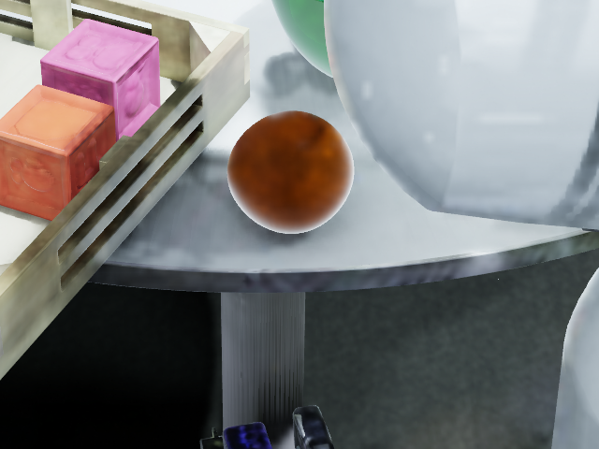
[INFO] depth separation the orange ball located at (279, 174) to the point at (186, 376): 103 centimeters
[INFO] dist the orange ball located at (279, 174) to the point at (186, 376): 105 centimeters
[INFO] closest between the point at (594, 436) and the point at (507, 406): The point at (594, 436)
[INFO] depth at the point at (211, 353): 209 centimeters
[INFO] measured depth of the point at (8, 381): 205 centimeters
